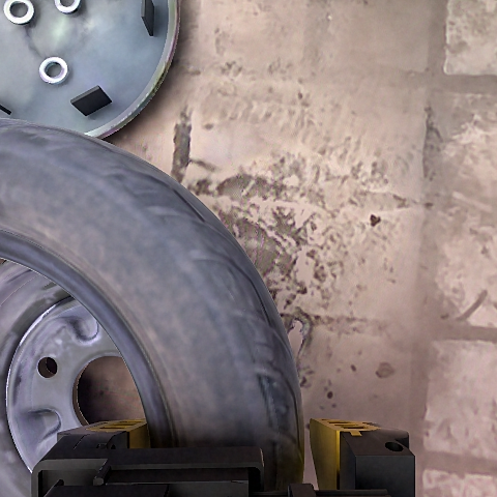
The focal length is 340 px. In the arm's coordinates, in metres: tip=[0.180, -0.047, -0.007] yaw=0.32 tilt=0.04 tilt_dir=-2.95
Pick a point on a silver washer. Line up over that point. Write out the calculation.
Silver washer: at (29, 4)
Spot straight below the gripper: (237, 413)
Error right in the image ≈ -0.174 m
Error up in the image ≈ 0.301 m
Image right, in the arm's axes = (cos(yaw), sin(yaw)) = (cos(0.32), sin(0.32)) = (0.949, 0.315)
Image up, in the arm's axes = (-sin(yaw), cos(yaw)) = (-0.315, 0.949)
Move = error right · image right + error up · image up = -0.174 · (0.949, 0.315) + 0.301 · (-0.315, 0.949) = (-0.260, 0.231) m
Goal = tip + move = (0.180, -0.047) + (-0.260, 0.231) = (-0.080, 0.184) m
Length of the move = √((-0.260)² + 0.231²) = 0.348 m
Already lined up (within 0.02 m)? 0.348 ≥ 0.02, so no
